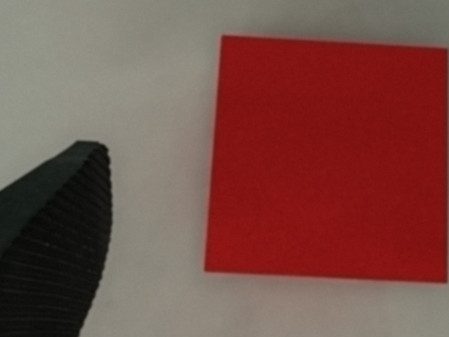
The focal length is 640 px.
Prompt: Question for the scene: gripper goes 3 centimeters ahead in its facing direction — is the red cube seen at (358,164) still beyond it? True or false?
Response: false

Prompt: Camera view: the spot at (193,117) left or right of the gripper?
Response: left

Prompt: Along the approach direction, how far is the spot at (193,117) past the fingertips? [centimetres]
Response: 6.6

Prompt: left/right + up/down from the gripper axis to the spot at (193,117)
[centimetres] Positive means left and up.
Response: (3.3, -1.6)

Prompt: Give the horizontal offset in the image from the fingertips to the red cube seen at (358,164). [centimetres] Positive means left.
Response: -0.9

